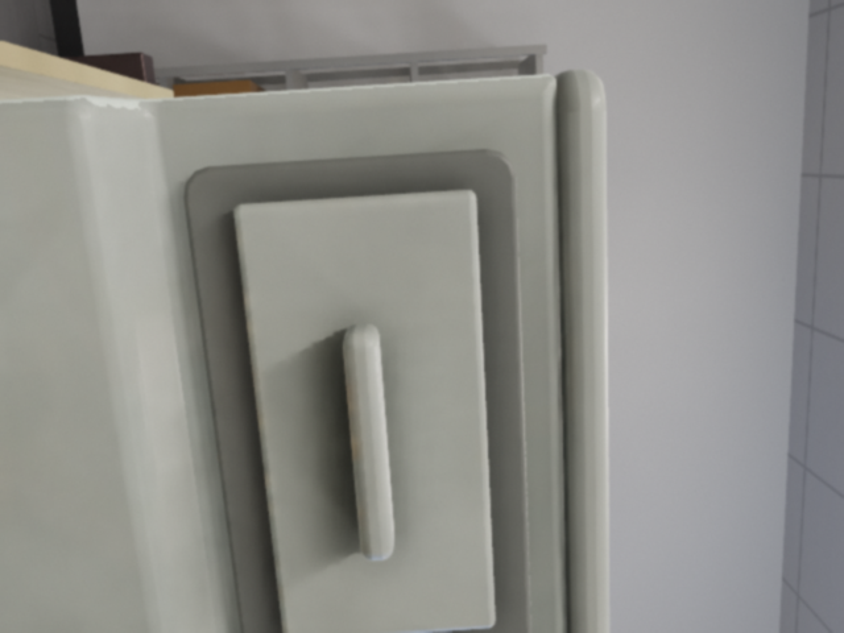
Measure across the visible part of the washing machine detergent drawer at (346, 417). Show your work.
Physical size: about 4.9 cm
Endpoints: (258, 423), (485, 408)
Size in the image = sqrt((485 - 258)^2 + (423 - 408)^2) = 227 px
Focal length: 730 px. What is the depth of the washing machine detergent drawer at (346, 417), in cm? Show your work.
Depth = focal length * physical size / size in the image = 730 * 4.9 / 227 = 15.8 cm
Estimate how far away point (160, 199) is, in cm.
15.3
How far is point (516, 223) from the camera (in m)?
0.15
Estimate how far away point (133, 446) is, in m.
0.15
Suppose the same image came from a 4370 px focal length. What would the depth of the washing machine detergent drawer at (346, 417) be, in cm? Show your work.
Depth = focal length * physical size / size in the image = 4370 * 4.9 / 227 = 94.3 cm
